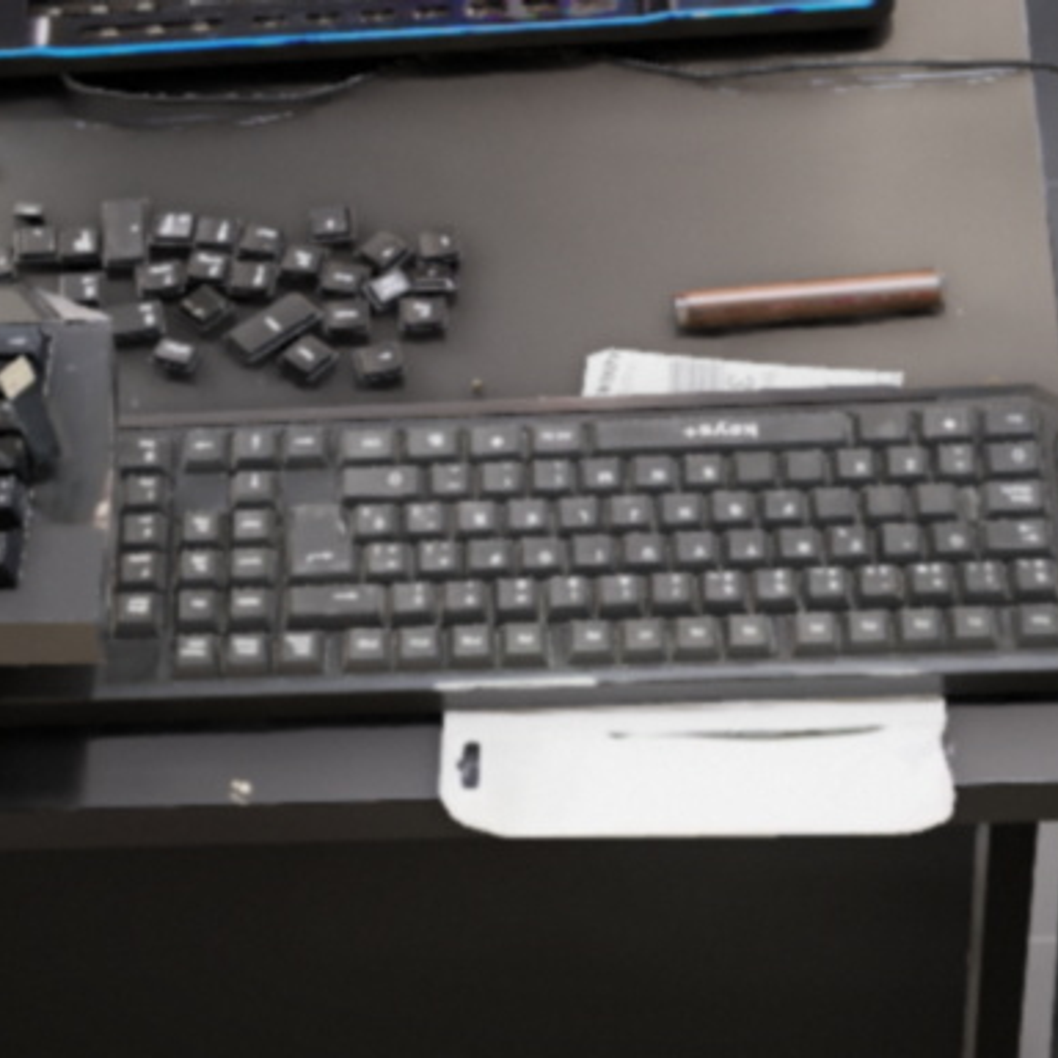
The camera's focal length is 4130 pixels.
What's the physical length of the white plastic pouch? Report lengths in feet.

0.6 ft.

